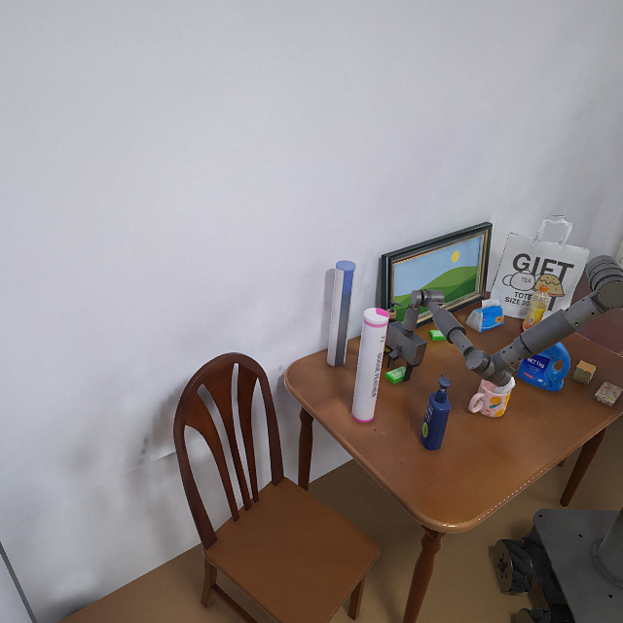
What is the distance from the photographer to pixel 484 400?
1.648m

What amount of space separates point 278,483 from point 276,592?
0.390 m

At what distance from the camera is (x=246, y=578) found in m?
1.509

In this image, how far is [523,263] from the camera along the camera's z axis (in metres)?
2.093

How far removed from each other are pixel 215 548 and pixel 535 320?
4.838 ft

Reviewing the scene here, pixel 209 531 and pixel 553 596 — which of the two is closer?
pixel 209 531

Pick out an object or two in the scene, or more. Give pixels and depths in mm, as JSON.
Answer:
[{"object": "pink white cylinder", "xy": [367, 385], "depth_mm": 1530}, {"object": "white blue cylinder", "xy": [336, 335], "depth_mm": 1782}, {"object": "brown wooden chair", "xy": [303, 583], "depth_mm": 1505}, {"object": "pink mug", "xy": [496, 402], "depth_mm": 1627}, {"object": "clear plastic bottle", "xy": [535, 305], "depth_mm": 2019}, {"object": "blue tissue pack", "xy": [479, 323], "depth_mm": 2075}]

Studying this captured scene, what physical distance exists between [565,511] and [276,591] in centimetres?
115.6

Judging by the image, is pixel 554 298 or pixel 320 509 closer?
pixel 320 509

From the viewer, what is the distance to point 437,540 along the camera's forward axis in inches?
56.97

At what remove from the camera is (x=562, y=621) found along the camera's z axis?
5.624 ft

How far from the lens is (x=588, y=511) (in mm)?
1932

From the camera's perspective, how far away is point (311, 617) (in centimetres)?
142.3

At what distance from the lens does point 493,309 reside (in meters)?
2.101

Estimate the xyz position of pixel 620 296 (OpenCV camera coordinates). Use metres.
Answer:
(0.716, -0.035, 1.174)

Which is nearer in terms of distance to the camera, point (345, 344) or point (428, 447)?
point (428, 447)

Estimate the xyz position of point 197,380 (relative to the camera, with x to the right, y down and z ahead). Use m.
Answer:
(-0.320, 0.192, 1.418)

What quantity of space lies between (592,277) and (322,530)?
1111 mm
